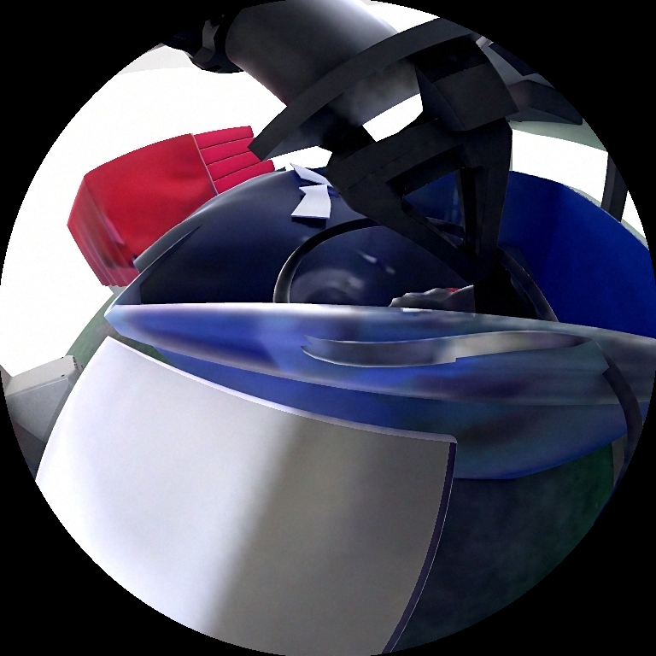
* **deeper of the spot at pixel 461,181 and the white strip near 314,203:** The white strip near 314,203
* **the spot at pixel 197,189 depth value:** 94.1 centimetres
* **sensor-to-spot at pixel 205,305 distance:** 10.0 centimetres
* **the spot at pixel 448,251 z-depth:** 8.8 centimetres
